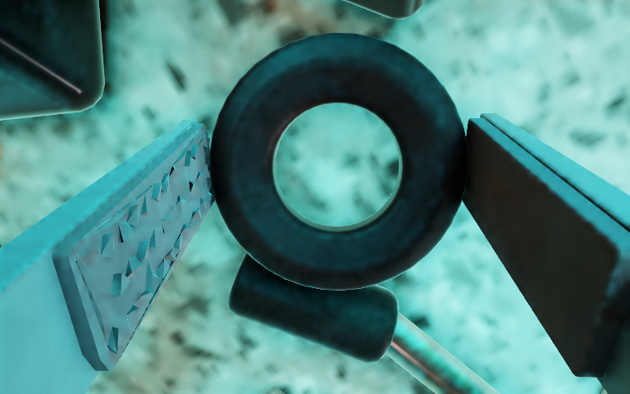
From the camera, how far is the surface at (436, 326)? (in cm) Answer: 13.1 centimeters.
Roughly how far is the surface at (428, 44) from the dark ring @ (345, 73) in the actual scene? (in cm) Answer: 4.1 centimeters.
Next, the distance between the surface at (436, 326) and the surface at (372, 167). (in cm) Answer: 5.6 centimeters.
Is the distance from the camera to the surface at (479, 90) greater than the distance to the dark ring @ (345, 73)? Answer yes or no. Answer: Yes.
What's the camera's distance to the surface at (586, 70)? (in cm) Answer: 11.3 centimeters.
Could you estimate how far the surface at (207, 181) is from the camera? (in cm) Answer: 9.5 centimeters.
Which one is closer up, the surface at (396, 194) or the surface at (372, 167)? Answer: The surface at (396, 194).
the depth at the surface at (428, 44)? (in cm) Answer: 11.4 centimeters.
